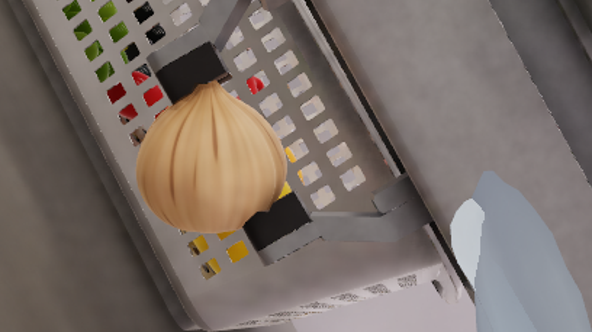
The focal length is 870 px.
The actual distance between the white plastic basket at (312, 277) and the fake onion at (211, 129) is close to 5 inches.
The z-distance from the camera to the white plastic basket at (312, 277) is 13 inches.
